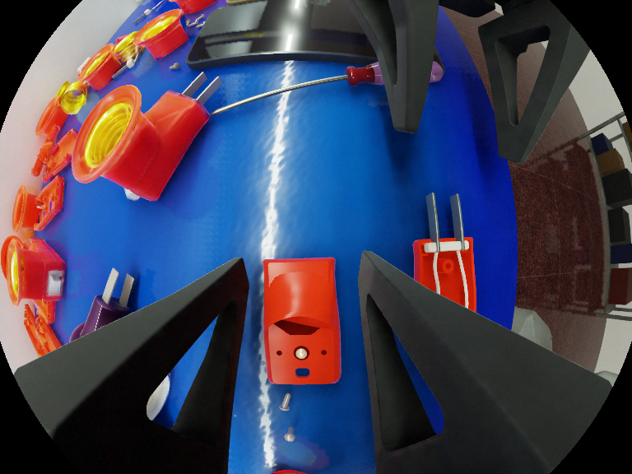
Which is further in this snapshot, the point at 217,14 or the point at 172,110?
the point at 217,14

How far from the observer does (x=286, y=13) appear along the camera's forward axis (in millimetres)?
102

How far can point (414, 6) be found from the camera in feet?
0.099

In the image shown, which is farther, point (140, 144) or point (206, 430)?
point (140, 144)

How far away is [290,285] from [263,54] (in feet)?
0.406

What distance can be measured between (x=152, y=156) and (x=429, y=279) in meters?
0.131

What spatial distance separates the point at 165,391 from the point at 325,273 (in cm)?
10.8

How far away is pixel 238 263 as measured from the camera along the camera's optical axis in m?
0.072

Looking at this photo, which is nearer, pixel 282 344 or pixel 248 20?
pixel 282 344

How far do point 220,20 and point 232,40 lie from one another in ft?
0.116

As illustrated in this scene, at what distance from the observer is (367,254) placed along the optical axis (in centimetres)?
7.0

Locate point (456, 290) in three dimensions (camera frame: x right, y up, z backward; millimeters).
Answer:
(64, -24, -90)

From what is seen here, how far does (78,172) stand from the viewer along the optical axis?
0.053 meters

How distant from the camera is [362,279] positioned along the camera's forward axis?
2.94 inches

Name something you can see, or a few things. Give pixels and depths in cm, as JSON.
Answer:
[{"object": "red plug cover", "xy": [309, 296], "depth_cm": 8.0}, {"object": "red handled screwdriver", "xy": [362, 73], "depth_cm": 9.2}, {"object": "red lamp socket", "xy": [129, 142], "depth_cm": 5.9}]

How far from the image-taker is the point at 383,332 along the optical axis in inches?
2.44

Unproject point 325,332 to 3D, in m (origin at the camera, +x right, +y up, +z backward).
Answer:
(0.004, -0.035, -0.081)

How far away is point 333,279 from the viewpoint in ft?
0.279
